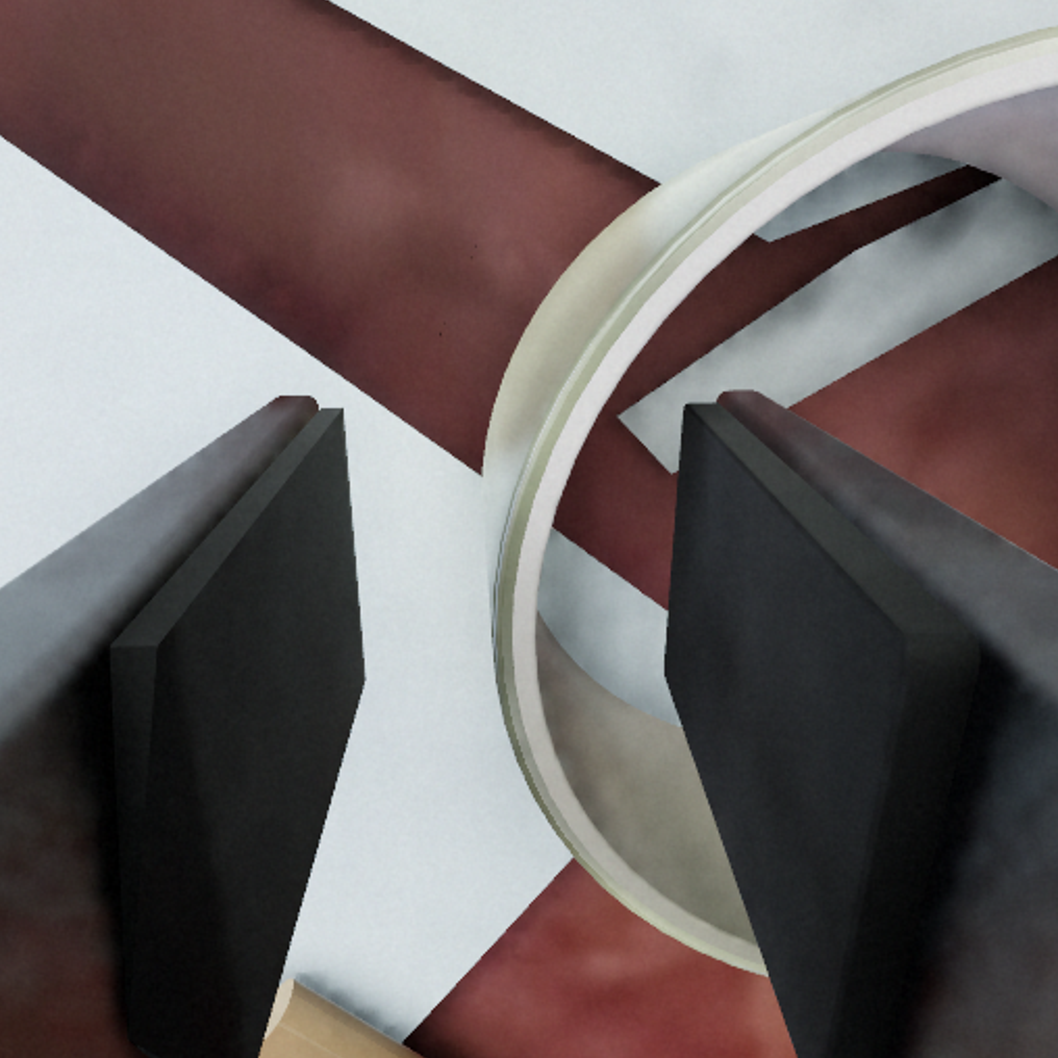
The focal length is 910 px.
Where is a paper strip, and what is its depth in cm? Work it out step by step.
Location: (890, 290)
Edge pixels: (820, 273), (870, 360)
Apparent size = √((870 − 820)² + (360 − 273)²) = 100 px
Actual size ≈ 1.3 cm
Distance = focal length × actual size / apparent size = 910 × 1.3 / 100 = 11.8 cm
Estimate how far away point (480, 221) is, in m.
0.110
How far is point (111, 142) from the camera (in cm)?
10.7
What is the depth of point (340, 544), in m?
0.081
